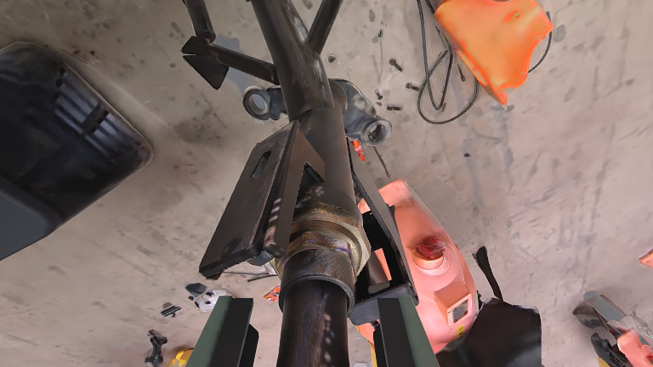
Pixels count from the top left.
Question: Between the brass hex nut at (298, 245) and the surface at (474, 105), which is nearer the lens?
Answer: the brass hex nut at (298, 245)

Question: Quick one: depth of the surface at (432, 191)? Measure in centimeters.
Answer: 96.2 cm

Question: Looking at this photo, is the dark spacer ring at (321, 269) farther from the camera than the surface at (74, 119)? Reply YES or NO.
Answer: NO

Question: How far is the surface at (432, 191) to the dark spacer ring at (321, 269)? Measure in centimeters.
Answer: 90.1 cm

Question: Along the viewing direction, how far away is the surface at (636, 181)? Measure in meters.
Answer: 1.199 m

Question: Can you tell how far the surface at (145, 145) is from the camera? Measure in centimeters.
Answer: 64.5 cm

